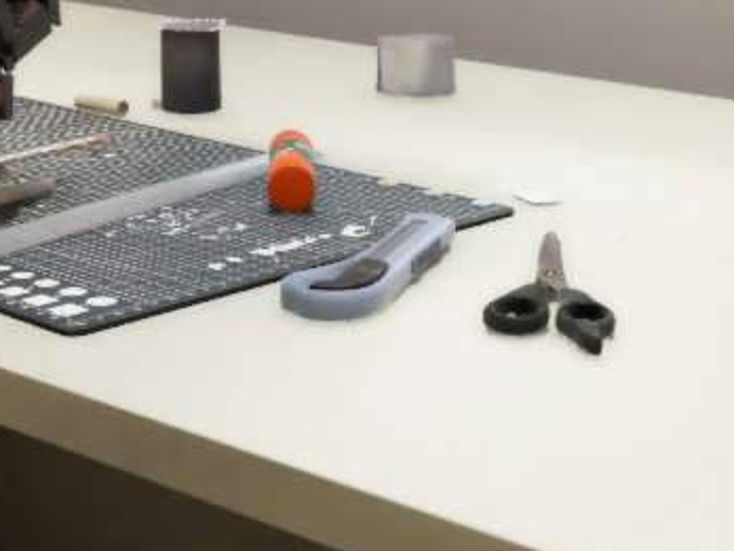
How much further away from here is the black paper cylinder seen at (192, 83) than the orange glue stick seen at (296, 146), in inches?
8.6
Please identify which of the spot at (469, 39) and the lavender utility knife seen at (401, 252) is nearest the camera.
lavender utility knife seen at (401, 252)
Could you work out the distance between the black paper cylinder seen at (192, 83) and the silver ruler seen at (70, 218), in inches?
12.3
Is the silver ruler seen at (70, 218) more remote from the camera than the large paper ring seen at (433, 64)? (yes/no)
no
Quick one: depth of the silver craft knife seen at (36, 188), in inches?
35.5
